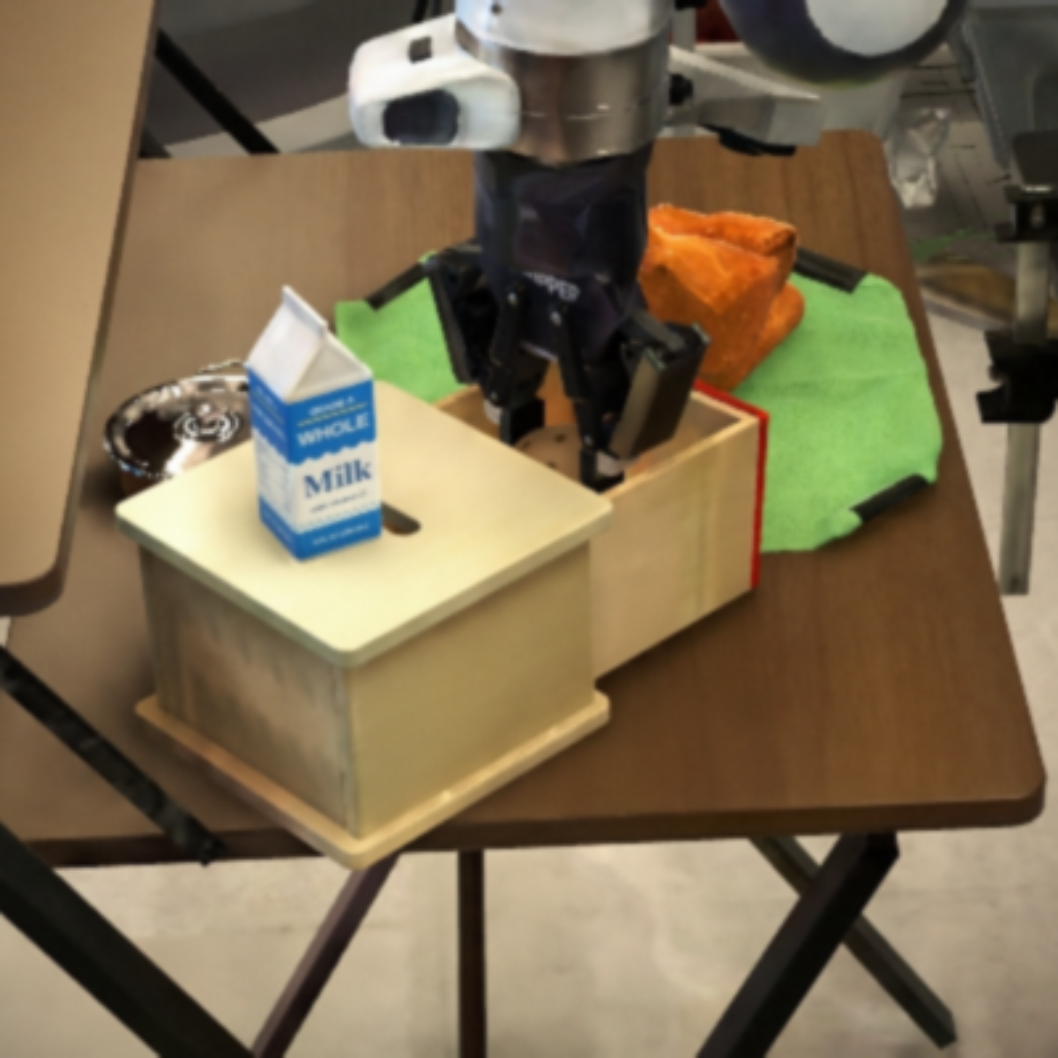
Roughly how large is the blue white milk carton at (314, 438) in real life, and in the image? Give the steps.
Actual span ~ 10.8 cm
Endpoints: (303, 301), (325, 557)
Span in the image = sqrt((325 - 303)**2 + (557 - 301)**2) = 257 px
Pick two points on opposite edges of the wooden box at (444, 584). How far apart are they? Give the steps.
Actual span ~ 22.7 cm
Endpoints: (145, 734), (610, 501)
Span in the image = sqrt((610 - 145)**2 + (734 - 501)**2) = 520 px
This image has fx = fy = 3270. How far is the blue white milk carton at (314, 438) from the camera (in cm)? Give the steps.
Depth = focal length * actual span / span in the image = 3270 * 10.8 / 257 = 137.4 cm
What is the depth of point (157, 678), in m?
1.396
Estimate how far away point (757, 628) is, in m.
1.459
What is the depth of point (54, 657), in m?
1.460
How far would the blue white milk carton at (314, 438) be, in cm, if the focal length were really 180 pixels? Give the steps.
Depth = focal length * actual span / span in the image = 180 * 10.8 / 257 = 7.6 cm
